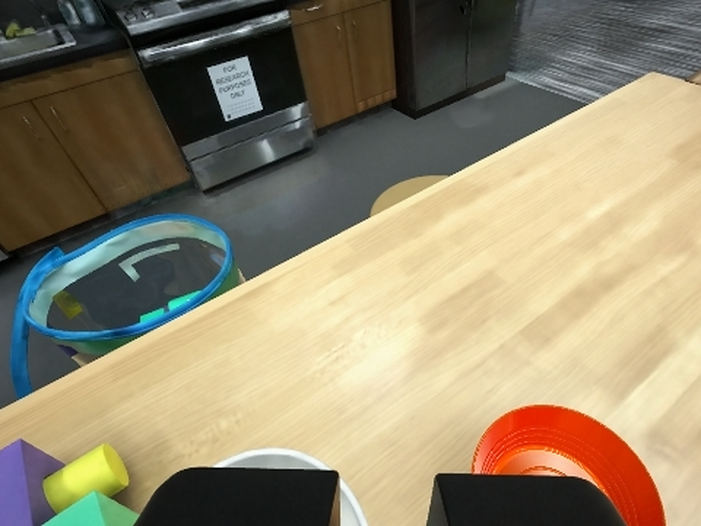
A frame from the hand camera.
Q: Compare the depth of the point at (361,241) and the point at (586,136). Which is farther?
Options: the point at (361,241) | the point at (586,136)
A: the point at (586,136)
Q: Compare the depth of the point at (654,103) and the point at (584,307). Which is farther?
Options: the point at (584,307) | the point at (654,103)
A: the point at (654,103)
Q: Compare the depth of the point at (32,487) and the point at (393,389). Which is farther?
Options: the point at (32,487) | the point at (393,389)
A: the point at (393,389)
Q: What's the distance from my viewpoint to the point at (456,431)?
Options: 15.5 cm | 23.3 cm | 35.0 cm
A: 35.0 cm
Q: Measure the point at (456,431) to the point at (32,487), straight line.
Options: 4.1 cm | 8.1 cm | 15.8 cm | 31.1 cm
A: 31.1 cm
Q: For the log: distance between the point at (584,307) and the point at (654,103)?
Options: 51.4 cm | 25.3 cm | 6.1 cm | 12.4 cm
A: 51.4 cm
